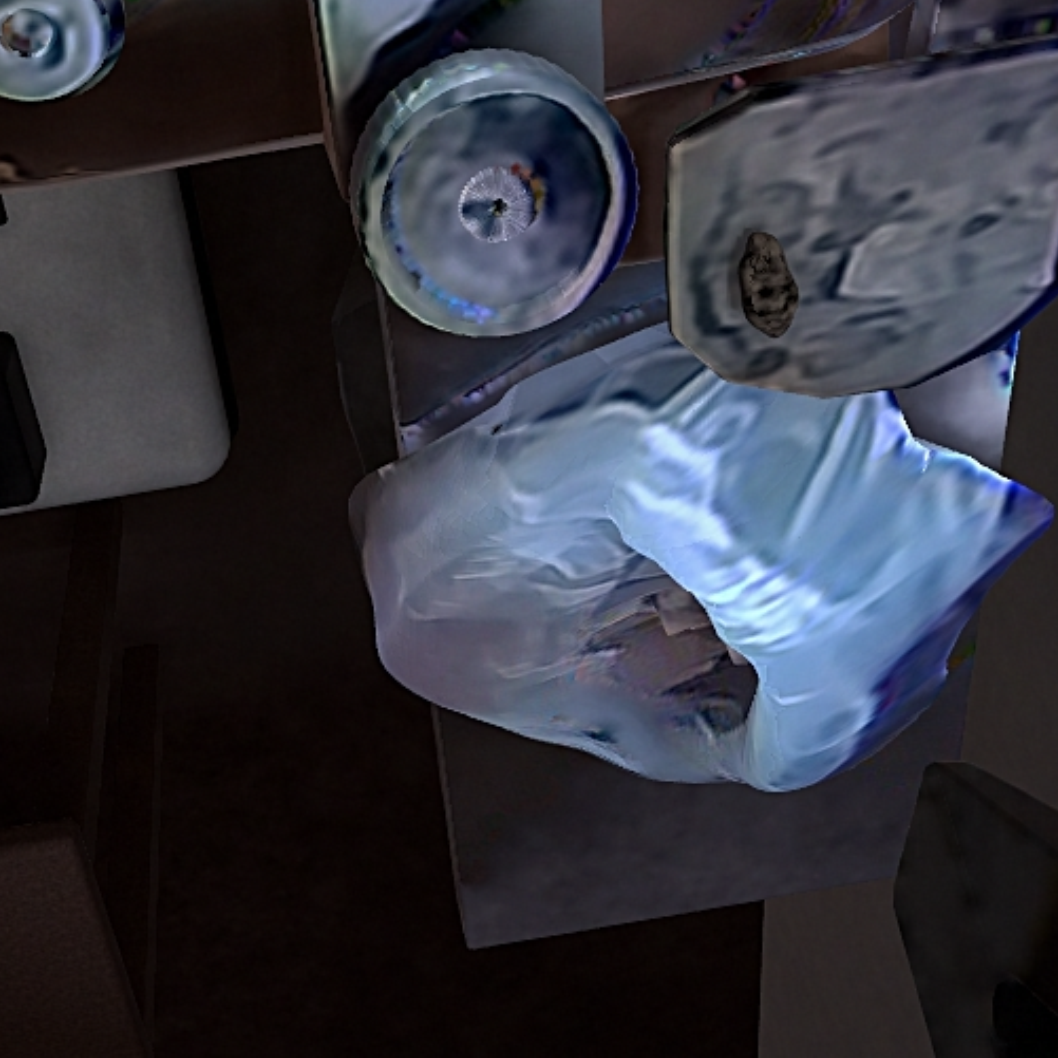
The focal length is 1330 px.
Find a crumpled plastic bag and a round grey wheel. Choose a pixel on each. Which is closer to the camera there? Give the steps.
Crumpled plastic bag: at (754, 602), depth ≈ 44.3 cm
Round grey wheel: at (476, 235), depth ≈ 23.4 cm
Depths: 23.4 < 44.3
Closer: round grey wheel
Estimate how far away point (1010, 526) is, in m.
0.517
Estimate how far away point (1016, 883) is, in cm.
8.2
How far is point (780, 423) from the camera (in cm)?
45.5
